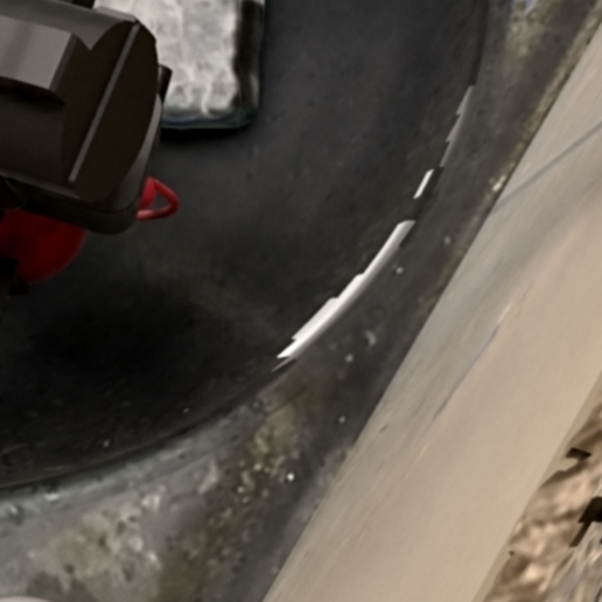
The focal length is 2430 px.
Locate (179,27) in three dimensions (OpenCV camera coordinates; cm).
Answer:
(-5.1, -11.4, 101.3)

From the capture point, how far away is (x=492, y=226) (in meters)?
0.845

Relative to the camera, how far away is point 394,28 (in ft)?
3.227

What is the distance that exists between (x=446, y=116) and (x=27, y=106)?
0.244 metres

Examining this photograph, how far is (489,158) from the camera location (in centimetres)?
88.6

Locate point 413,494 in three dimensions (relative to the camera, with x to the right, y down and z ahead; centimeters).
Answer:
(3.0, 5.2, 66.0)

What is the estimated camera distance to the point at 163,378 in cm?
95.1

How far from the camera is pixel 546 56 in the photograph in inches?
35.22

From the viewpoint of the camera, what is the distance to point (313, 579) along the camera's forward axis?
75.4 cm

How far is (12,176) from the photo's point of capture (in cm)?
74.5

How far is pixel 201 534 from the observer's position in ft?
2.822

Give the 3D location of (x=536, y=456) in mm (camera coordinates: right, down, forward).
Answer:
(51, 34, 526)

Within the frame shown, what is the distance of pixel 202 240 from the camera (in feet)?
3.295
